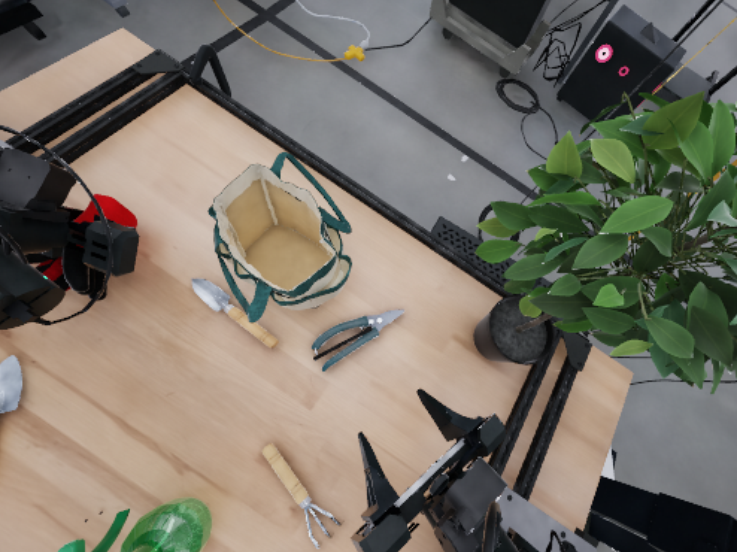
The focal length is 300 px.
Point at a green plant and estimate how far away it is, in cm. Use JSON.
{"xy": [691, 342], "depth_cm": 16.9}
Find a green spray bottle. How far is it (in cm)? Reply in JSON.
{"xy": [158, 551], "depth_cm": 32.6}
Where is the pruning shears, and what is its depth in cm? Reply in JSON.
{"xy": [369, 334], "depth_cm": 50.5}
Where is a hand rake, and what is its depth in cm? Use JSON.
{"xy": [291, 484], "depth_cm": 41.5}
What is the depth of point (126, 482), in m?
0.398
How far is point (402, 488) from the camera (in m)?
0.459
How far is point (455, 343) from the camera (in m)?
0.544
